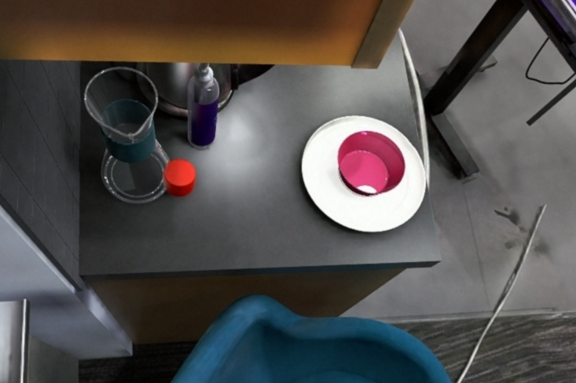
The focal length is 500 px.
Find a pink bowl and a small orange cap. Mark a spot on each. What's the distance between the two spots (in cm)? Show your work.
Pink bowl: at (365, 152), depth ≈ 90.6 cm
Small orange cap: at (174, 178), depth ≈ 80.4 cm
Gap across the image ≈ 33.4 cm
Depth gap = 90.6 - 80.4 = 10.2 cm
Straight-line distance = √(gap across the image² + depth gap²) = √(33.4² + 10.2²) = 34.9 cm
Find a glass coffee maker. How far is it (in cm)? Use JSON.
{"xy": [145, 162], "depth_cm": 74.3}
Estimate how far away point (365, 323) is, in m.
1.119
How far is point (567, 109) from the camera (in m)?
2.111
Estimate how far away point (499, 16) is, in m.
1.485
